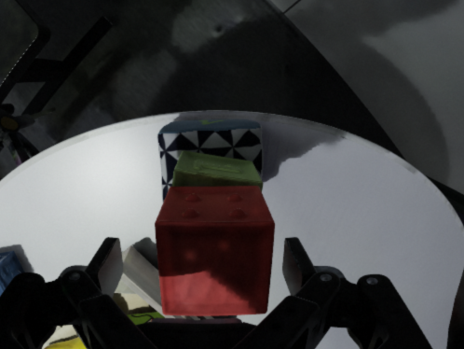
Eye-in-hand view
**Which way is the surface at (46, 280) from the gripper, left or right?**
Confirmed: left.

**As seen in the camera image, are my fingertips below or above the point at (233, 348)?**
In the camera image, the fingertips are above the point at (233, 348).

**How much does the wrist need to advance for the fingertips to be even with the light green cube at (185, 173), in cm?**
2.4 cm.

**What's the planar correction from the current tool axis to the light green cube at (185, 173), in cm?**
Move 1.0 cm to the left and 3.3 cm up.

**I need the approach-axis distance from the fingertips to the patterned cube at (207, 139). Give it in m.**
About 0.076 m along the axis.

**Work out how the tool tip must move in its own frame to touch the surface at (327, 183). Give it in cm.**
In the end effector's own frame, reaching the surface at (327, 183) takes a move of 12.9 cm to the right, 1.9 cm down and 15.8 cm forward.

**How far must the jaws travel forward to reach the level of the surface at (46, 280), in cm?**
15.8 cm ahead.

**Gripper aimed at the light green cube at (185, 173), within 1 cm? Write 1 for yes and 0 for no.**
0

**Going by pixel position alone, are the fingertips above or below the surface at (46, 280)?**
The fingertips appear above the surface at (46, 280) in the image.

